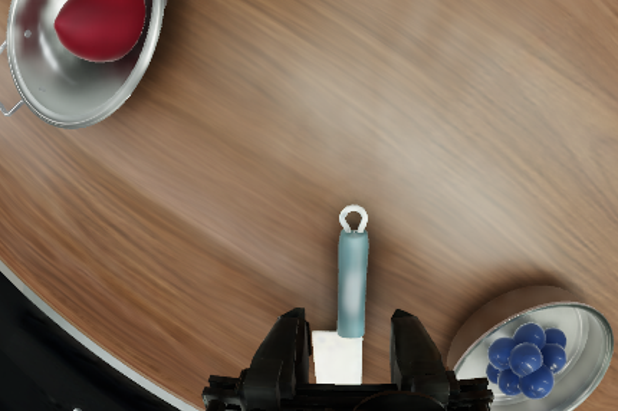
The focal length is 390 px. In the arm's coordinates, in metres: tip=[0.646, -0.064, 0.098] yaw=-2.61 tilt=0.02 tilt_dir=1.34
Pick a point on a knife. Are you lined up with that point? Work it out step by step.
Knife: pixel (345, 354)
Going straight down, the gripper lands at: (351, 307)
Error right in the image ≈ -0.003 m
Error up in the image ≈ -0.034 m
Image right, in the arm's axes = (cos(yaw), sin(yaw)) = (cos(-2.61), sin(-2.61)) = (-0.862, -0.507)
Image up, in the arm's axes = (-sin(yaw), cos(yaw)) = (0.507, -0.862)
Move = error right × image right + error up × image up = -0.003 × (-0.862, -0.507) + (-0.034) × (0.507, -0.862) = (-0.015, 0.031) m
New position = tip + move = (0.646, -0.064) + (-0.015, 0.031) = (0.631, -0.033) m
Length of the move = √((-0.015)² + 0.031²) = 0.034 m
Lined up (within 0.02 m)? 0.034 ≥ 0.02, so no
